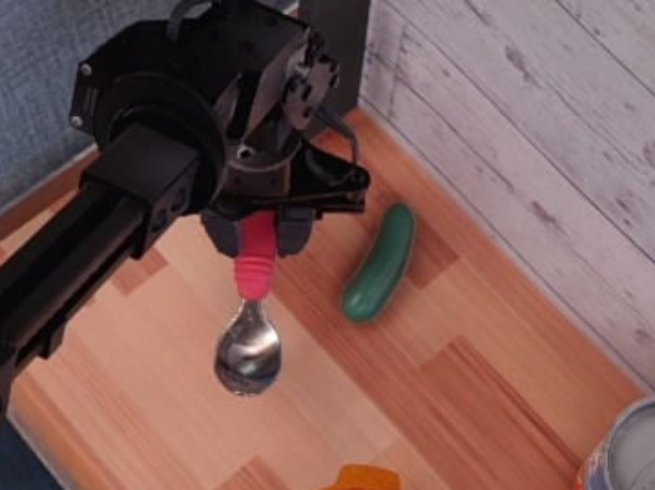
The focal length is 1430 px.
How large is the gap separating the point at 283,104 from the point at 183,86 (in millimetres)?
79

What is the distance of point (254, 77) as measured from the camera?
0.504 meters

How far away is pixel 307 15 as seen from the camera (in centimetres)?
66.6

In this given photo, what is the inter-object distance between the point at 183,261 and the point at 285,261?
5.3 cm

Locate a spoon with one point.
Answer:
[243, 341]

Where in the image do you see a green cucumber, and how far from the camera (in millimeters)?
[387, 254], 733 millimeters

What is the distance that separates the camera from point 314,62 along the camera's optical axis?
0.544m

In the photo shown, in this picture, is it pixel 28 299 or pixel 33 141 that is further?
pixel 33 141

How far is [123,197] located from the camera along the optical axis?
1.471 feet

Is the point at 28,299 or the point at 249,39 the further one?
the point at 249,39

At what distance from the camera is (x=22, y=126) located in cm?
75.0

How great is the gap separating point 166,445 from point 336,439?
0.274 ft

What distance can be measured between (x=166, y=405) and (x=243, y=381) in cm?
6.7

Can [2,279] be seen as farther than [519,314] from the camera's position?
No

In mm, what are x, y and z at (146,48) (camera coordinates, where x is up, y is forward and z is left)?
(68, 492, 62)

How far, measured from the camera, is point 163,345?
0.734 metres

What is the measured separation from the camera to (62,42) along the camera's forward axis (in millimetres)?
722

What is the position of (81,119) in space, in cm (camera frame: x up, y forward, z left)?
(4.3, 49.7, 8.5)

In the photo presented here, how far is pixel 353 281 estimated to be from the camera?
72.9 centimetres
